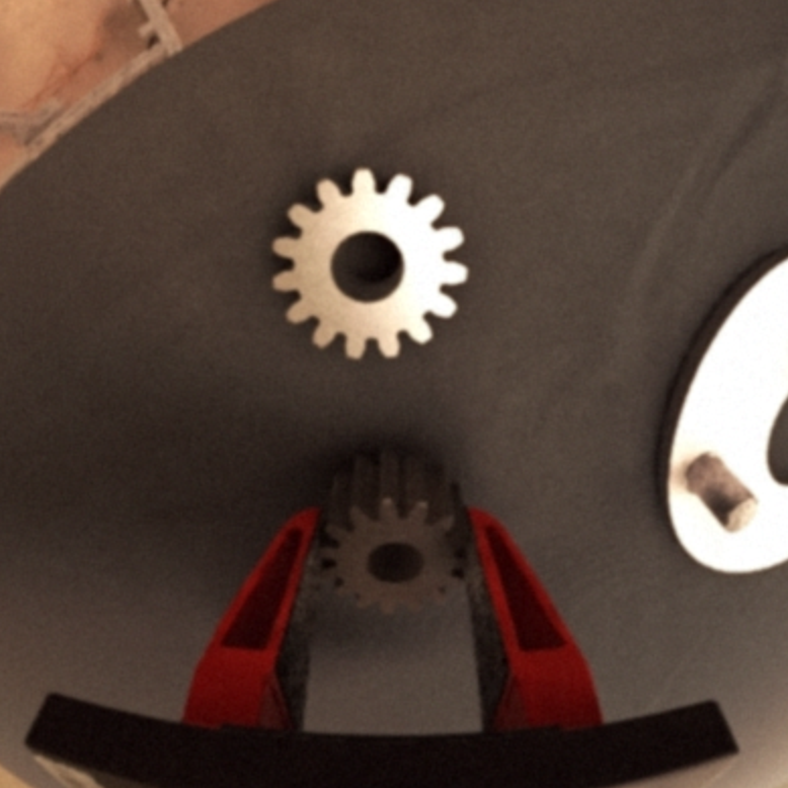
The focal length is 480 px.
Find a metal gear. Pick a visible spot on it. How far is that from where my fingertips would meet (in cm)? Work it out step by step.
Where the fingertips would meet: at (393, 511), depth ≈ 13.5 cm
Metal gear: at (377, 515), depth ≈ 11.9 cm
Forward = object depth - fingertip depth = 11.9 - 13.5 = -1.6 cm
Right of the fingertips ≈ -0.4 cm
Down from the fingertips ≈ -0.2 cm
Total distance = √(forward² + right² + down²) = √((-1.6)² + (-0.4)² + (-0.2)²) = 1.7 cm
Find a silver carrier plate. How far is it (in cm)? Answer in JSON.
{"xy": [770, 341], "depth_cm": 11.9}
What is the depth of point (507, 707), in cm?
7.7
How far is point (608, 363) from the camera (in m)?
0.133
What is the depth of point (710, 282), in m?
0.120
